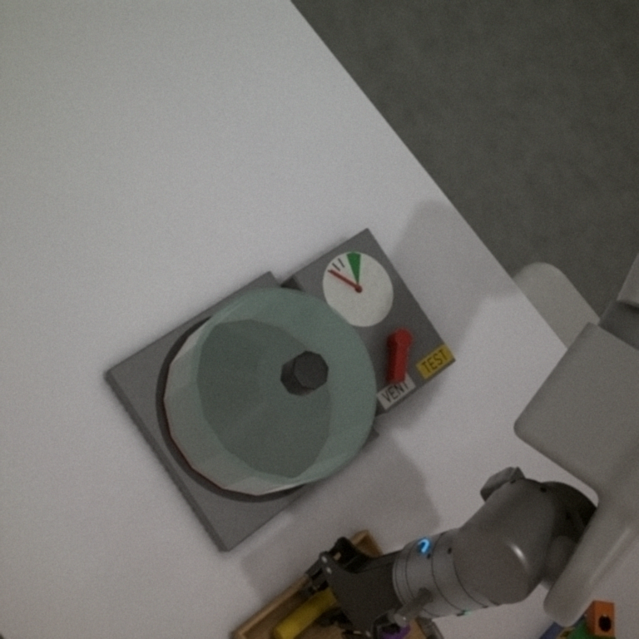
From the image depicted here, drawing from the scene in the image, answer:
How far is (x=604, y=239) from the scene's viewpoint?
85.03 inches

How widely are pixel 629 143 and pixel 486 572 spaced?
177.9cm

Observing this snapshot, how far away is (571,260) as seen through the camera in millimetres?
2107

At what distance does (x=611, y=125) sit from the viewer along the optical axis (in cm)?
225.8

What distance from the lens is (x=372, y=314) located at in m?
0.964

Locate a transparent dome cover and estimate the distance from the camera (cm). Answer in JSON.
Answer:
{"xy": [293, 353], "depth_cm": 83.1}

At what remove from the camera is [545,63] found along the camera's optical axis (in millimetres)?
2227

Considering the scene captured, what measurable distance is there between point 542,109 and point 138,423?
1537mm

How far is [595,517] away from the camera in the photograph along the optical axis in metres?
0.639

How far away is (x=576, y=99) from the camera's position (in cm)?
223.5

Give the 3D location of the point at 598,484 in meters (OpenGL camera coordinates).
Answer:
(0.171, -0.101, -0.642)

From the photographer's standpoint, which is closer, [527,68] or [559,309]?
[559,309]

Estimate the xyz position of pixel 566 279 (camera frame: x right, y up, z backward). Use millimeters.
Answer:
(414, 66, -1754)

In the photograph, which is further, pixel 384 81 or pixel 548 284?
pixel 384 81

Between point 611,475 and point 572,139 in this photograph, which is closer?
point 611,475

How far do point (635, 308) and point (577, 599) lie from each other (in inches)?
7.46

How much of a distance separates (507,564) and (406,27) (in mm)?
1623

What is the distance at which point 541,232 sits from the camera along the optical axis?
2095mm
